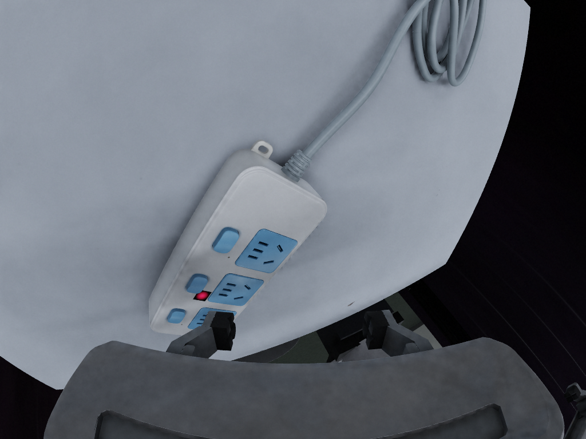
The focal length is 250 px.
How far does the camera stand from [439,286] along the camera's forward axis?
1484mm

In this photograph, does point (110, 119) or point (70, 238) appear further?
point (70, 238)

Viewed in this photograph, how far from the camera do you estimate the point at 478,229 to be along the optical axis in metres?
1.070

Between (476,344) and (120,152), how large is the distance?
20.8cm

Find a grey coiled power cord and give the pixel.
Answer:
(461, 8)

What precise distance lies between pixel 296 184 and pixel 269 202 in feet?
0.061

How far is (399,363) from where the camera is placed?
0.276ft

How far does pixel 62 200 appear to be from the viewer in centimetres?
11.1

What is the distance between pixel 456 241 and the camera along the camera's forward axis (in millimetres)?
414

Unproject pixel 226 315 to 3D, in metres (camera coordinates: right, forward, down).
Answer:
(-0.037, 0.133, 0.055)

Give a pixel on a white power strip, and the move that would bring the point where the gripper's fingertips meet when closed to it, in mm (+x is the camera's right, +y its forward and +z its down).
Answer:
(258, 207), offset (-23, 1, -68)

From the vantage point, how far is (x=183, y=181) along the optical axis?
0.145 meters

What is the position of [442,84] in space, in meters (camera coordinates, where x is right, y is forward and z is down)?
(0.132, 0.175, -0.120)

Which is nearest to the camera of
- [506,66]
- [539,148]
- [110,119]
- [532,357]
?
[110,119]

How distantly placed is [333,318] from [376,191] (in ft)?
0.763

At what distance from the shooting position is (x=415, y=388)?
7.1cm

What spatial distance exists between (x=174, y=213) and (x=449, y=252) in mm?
484

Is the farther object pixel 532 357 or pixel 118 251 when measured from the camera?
pixel 532 357

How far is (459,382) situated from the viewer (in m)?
0.068
